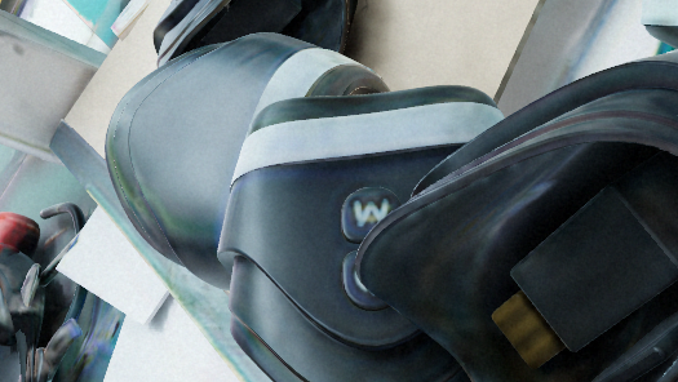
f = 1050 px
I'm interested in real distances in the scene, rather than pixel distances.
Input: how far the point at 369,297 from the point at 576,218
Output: Roughly 38 millimeters.
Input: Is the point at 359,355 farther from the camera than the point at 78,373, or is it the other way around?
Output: The point at 78,373.
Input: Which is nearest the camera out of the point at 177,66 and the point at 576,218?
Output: The point at 576,218.
